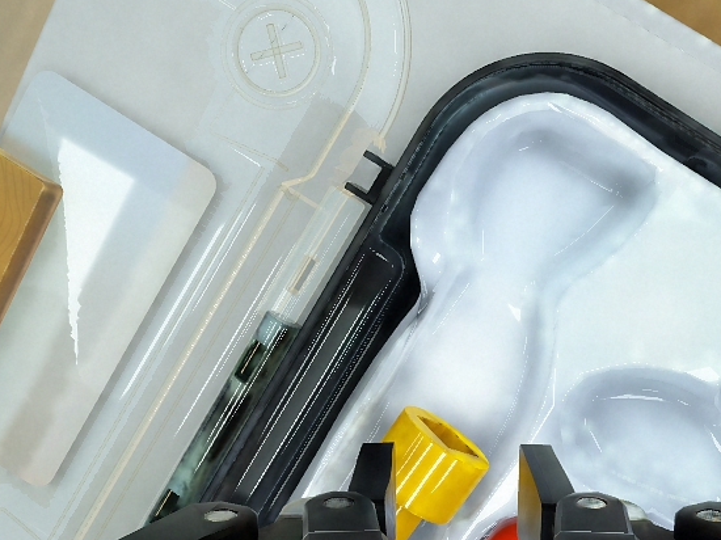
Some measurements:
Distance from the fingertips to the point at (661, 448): 88 millimeters.
